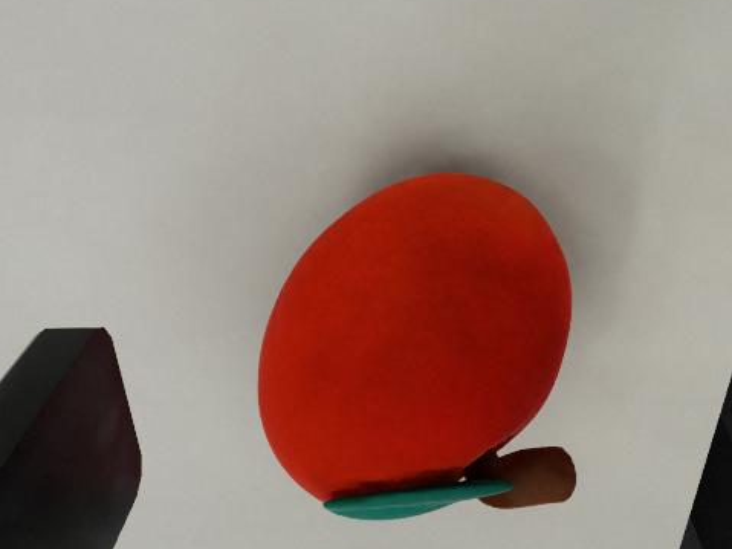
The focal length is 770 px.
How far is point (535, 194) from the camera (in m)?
0.200
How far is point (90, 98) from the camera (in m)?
0.186
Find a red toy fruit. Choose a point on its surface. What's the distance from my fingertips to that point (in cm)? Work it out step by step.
Where the fingertips would meet: at (525, 328), depth ~ 9.4 cm
Red toy fruit: at (364, 399), depth ~ 14.7 cm
Forward = object depth - fingertip depth = 14.7 - 9.4 = 5.3 cm
Right of the fingertips ~ -2.5 cm
Down from the fingertips ~ 1.9 cm
Straight-line distance = sqrt(forward**2 + right**2 + down**2) = sqrt(5.3**2 + (-2.5)**2 + 1.9**2) = 6.2 cm
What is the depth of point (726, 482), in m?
0.865
